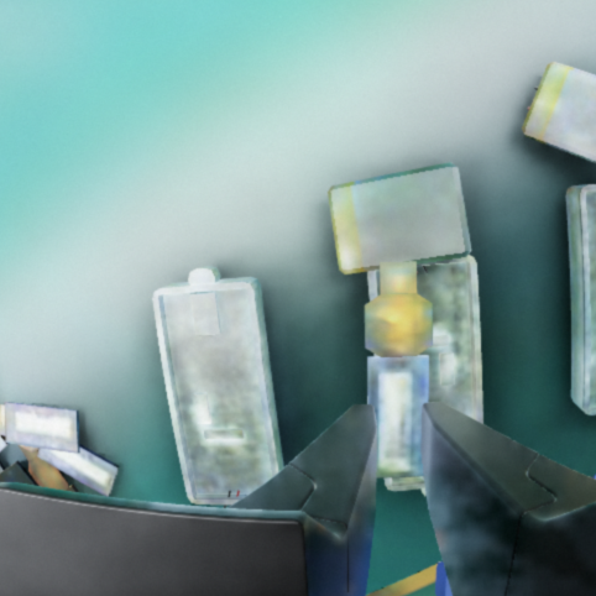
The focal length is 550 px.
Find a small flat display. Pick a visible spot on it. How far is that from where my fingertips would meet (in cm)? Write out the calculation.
Where the fingertips would meet: at (393, 428), depth ~ 10.5 cm
Small flat display: at (407, 386), depth ~ 10.3 cm
Ahead = object depth - fingertip depth = 10.3 - 10.5 = -0.2 cm
Right of the fingertips ~ 0.2 cm
Down from the fingertips ~ -1.0 cm
Total distance = sqrt(ahead**2 + right**2 + down**2) = sqrt((-0.2)**2 + 0.2**2 + (-1.0)**2) = 1.0 cm
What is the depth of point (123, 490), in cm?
14.2
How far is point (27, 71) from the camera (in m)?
0.131
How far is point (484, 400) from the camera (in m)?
0.137
